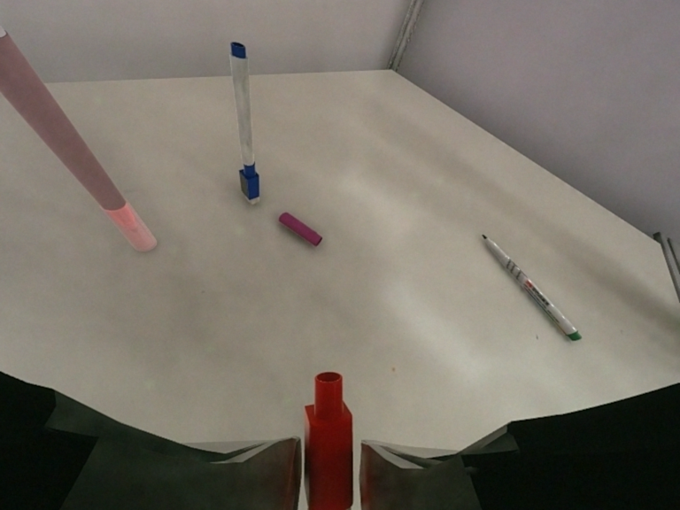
What's the camera depth reading for the clear pink pen cap at x=135, y=235?
(A) 141 millimetres
(B) 70 millimetres
A
What's the camera depth reading for the blue pen cap at x=251, y=175?
(A) 179 millimetres
(B) 86 millimetres
A
What's the camera depth reading for the point at x=198, y=431?
(A) 25 millimetres
(B) 54 millimetres
(C) 242 millimetres
(D) 114 millimetres
D
What's the camera depth reading for the white pen at x=242, y=116?
(A) 414 millimetres
(B) 241 millimetres
(C) 141 millimetres
(D) 82 millimetres
C
What's the camera depth reading for the red pen cap at x=328, y=426?
(A) 14 millimetres
(B) 30 millimetres
(C) 128 millimetres
(D) 62 millimetres
D
